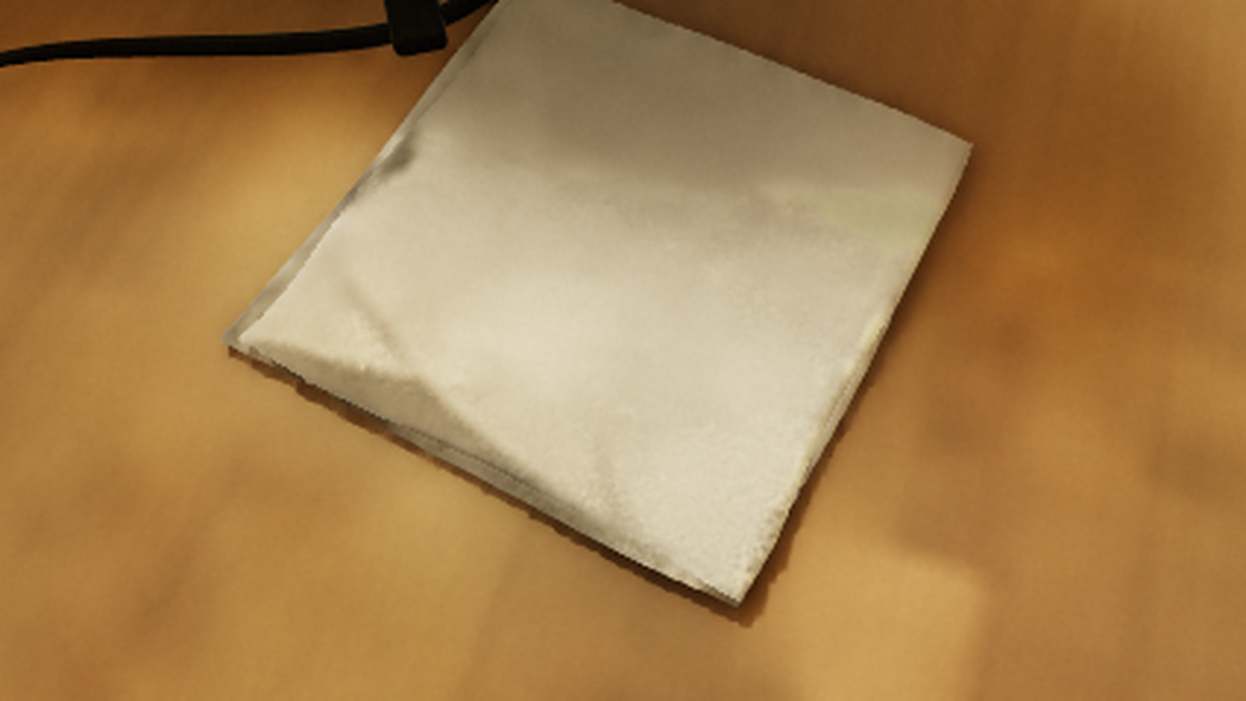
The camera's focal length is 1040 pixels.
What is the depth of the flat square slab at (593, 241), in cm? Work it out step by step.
Actual size ~ 24.9 cm
Edge pixels: (392, 135), (858, 382)
Size in the image = sqrt((858 - 392)**2 + (382 - 135)**2) = 527 px
Distance from the camera = focal length * actual size / size in the image = 1040 * 24.9 / 527 = 49.1 cm
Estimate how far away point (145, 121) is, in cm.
51.3
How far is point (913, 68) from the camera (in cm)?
53.7
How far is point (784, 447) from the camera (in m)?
0.430
